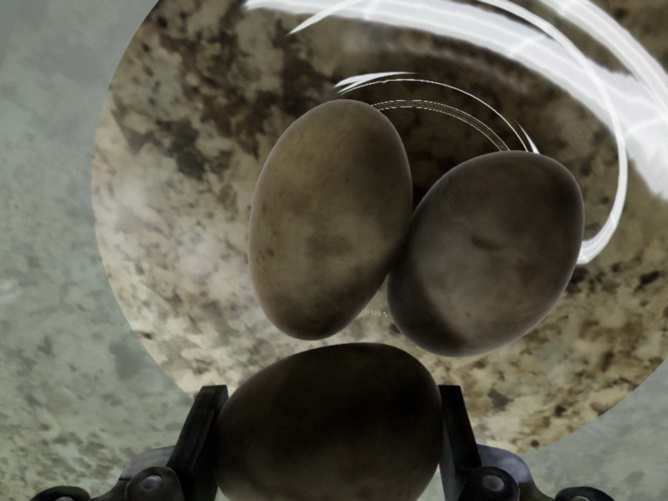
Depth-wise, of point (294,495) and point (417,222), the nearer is point (294,495).
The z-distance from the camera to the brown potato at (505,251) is 13.8 centimeters.
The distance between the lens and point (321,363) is 14.8 centimeters.
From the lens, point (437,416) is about 14.9 centimeters away.
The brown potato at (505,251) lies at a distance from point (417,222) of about 2.9 centimeters.
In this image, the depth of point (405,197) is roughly 15.0 centimeters.
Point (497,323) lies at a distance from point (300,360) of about 5.7 centimeters.
